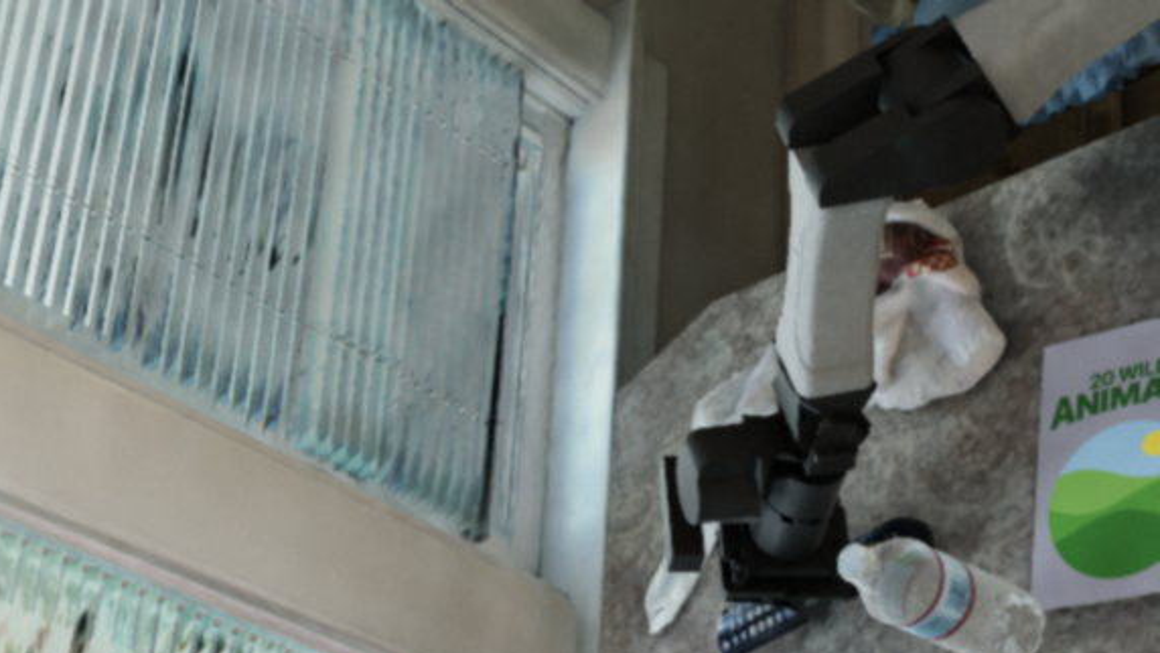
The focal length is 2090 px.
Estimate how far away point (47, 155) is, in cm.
172.3
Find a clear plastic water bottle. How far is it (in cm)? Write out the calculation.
Pixel: (915, 568)
Endpoints: (936, 644), (969, 565)
Span in pixels = sqrt((969 - 936)^2 + (644 - 565)^2) = 86 px
Physical span: about 6.3 cm
Distance from the camera = focal length * physical span / span in pixels = 2090 * 6.3 / 86 = 153.1 cm
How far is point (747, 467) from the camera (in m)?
1.514
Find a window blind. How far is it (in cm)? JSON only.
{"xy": [426, 297], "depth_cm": 202.9}
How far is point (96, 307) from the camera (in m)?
1.727
